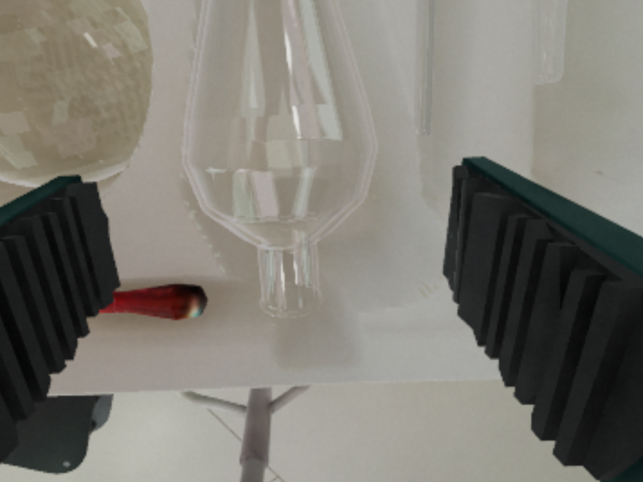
Input: Is the clear glass separating funnel @ (287,90) located more distant from the camera compared to point (474,258)? Reply YES or NO.
Output: YES
Input: Quick one: depth of point (231,315)? Tell me briefly.
Output: In camera coordinates, point (231,315) has a depth of 132 millimeters.
Input: How far away from the viewer does point (134,416) sit? Tell me briefly.
Output: From the lens, point (134,416) is about 1238 millimeters away.
Input: How far is the clear glass separating funnel @ (287,90) from point (384,443)? Tell me briefly.
Output: distance from the clear glass separating funnel @ (287,90) to point (384,443) is roughly 1416 millimeters
